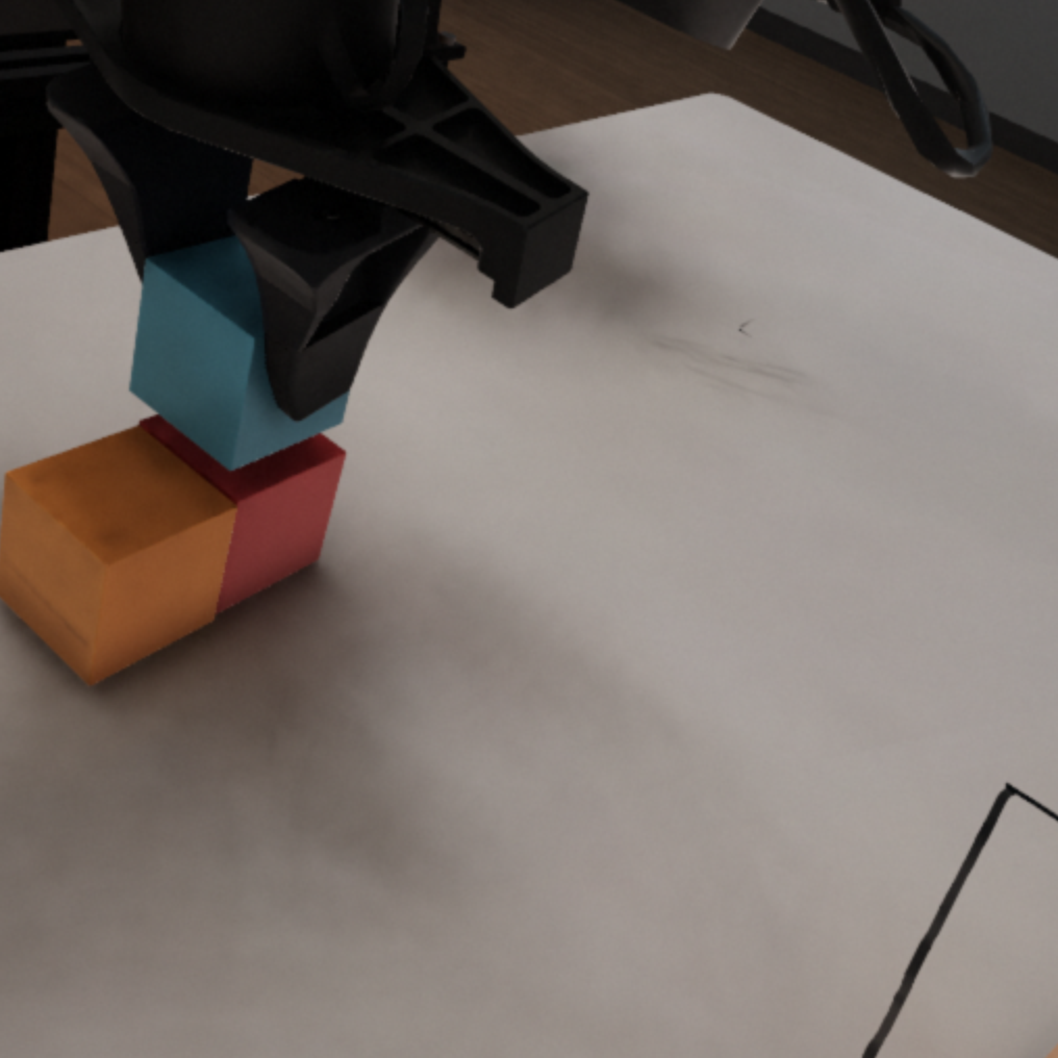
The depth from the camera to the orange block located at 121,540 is 30.1 centimeters.
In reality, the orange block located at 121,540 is 6.1 centimeters wide.
